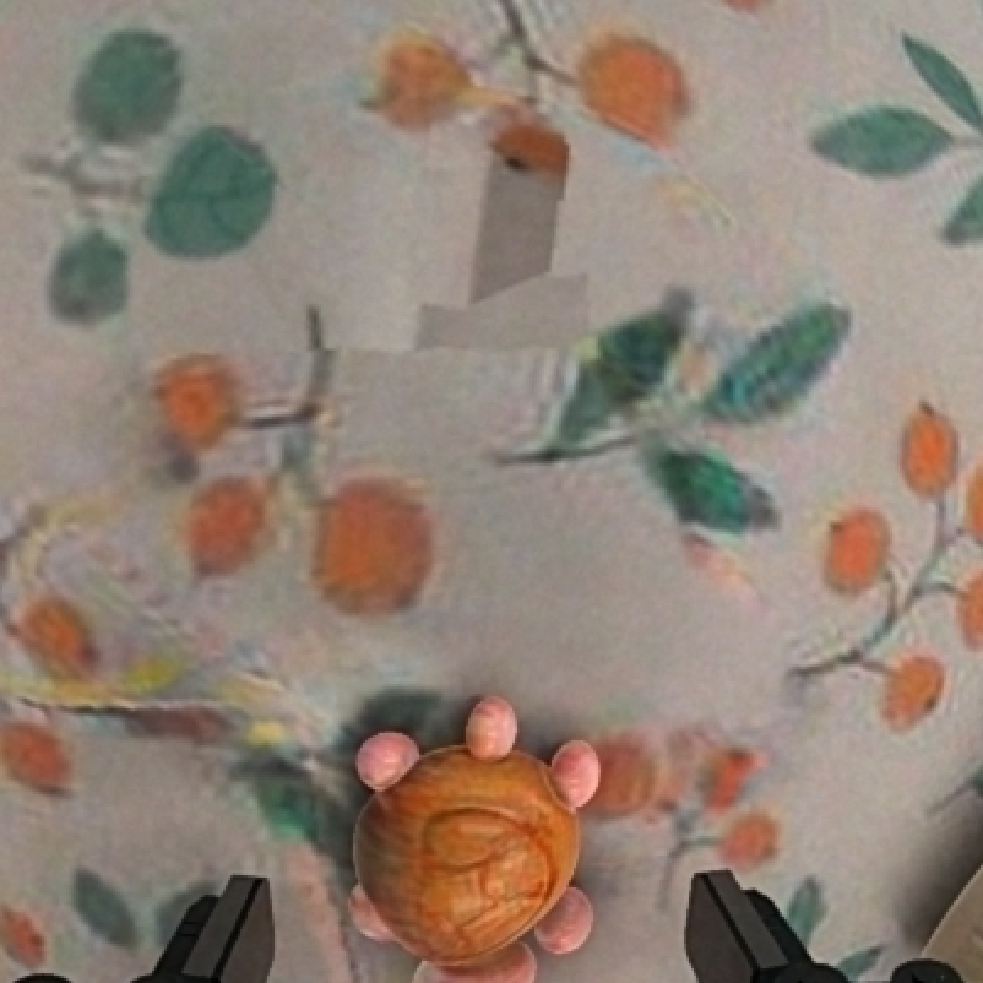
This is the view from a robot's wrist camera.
Which way should the end effector shift to line up with the spot at (567, 824), left or right?
a) left b) right
b
Which way should the end effector shift to line up with the spot at (381, 844), left or right?
a) left b) right
a
Which way should the end effector shift to line up with the spot at (565, 751), left or right?
a) left b) right
b
In the end effector frame, what up/down move lines me up with the spot at (565, 751)?
a) down by 2.9 cm b) up by 2.9 cm
b
Up or down from the gripper's aim in the wrist cam: how far to the spot at (381, 844) in cm?
up by 1.2 cm
